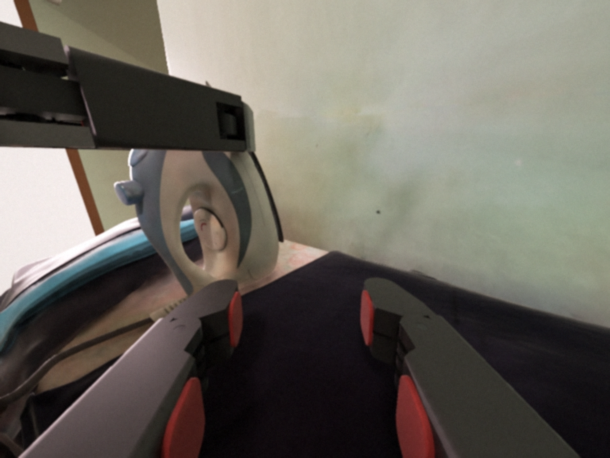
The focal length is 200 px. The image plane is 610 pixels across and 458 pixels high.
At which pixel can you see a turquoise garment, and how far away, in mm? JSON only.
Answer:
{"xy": [19, 308], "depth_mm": 216}

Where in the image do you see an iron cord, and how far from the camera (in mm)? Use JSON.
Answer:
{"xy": [54, 362], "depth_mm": 159}

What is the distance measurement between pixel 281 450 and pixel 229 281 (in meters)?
0.113

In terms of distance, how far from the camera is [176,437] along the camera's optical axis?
6.8 centimetres

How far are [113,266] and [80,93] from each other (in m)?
0.263

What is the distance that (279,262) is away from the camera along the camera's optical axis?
1.180ft

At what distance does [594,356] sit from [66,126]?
16.36 inches

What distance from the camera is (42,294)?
222 mm

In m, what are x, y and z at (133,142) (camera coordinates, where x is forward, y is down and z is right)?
(0.106, -0.046, -0.092)

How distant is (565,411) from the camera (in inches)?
5.66

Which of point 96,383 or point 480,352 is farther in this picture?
point 480,352

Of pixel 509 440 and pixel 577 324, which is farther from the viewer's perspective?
pixel 577 324

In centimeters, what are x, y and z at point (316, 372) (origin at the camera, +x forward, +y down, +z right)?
(16.9, 12.3, 1.0)

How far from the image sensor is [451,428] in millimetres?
62

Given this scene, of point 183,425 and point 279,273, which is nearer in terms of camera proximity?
point 183,425

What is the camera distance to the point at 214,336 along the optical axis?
0.128 meters

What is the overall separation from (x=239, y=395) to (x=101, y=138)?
0.610 ft

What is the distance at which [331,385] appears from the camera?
0.525ft

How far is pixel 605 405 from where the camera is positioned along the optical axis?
0.146 m
